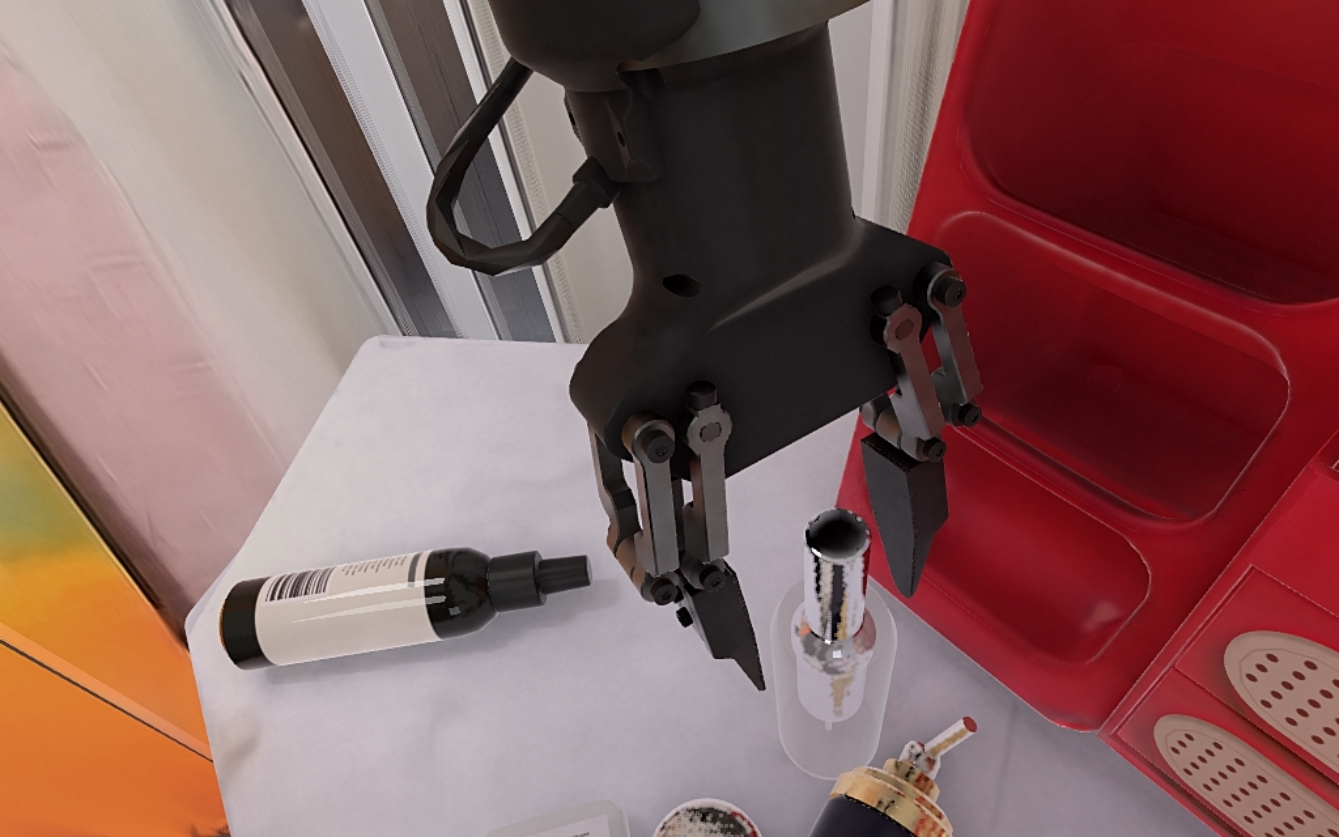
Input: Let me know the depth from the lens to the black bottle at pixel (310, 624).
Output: roughly 13.4 in
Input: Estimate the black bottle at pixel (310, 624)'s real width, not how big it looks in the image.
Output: roughly 1.5 in
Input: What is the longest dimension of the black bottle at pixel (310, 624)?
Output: roughly 4.5 in
